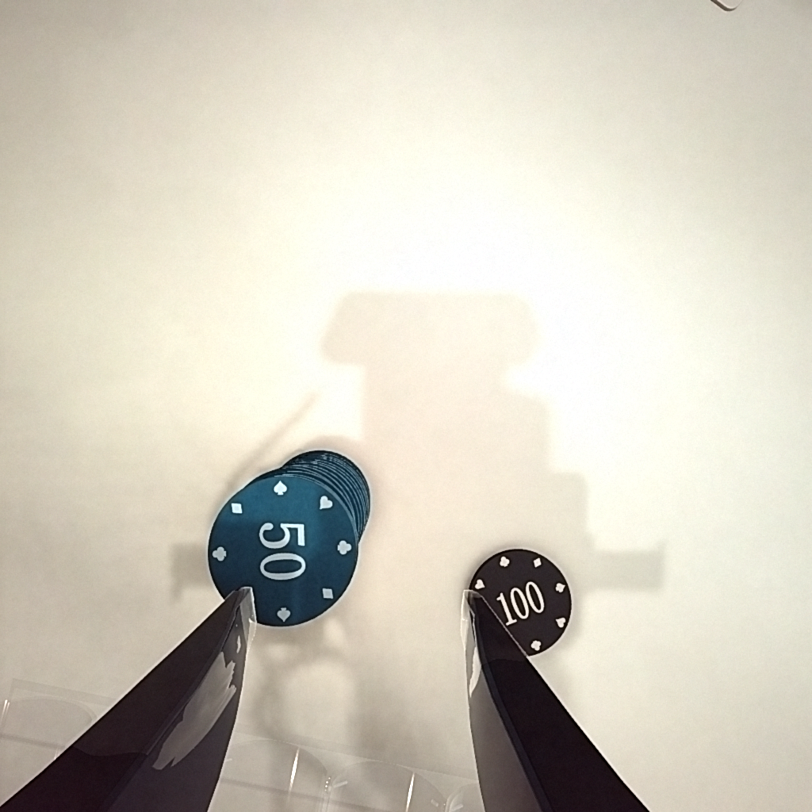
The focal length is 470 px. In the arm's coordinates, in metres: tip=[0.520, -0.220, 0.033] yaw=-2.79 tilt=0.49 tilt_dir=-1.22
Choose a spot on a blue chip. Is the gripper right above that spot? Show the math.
Blue chip: pixel (289, 571)
Spot straight below the gripper: (377, 539)
Gap right in the picture: about -0.020 m
Gap up in the picture: about 0.003 m
Picture right, in the arm's axes = (cos(yaw), sin(yaw)) = (cos(-2.79), sin(-2.79)) = (-0.939, -0.344)
Picture up, in the arm's axes = (-sin(yaw), cos(yaw)) = (0.344, -0.939)
Move = gap right * picture right + gap up * picture up = -0.020 * (-0.939, -0.344) + 0.003 * (0.344, -0.939) = (0.020, 0.004) m
Goal = tip + move = (0.520, -0.220) + (0.020, 0.004) = (0.540, -0.216) m
Length of the move = sqrt(0.020^2 + 0.004^2) = 0.02040 m
Lined up (within 0.02 m)? 0.02040 >= 0.02, so no
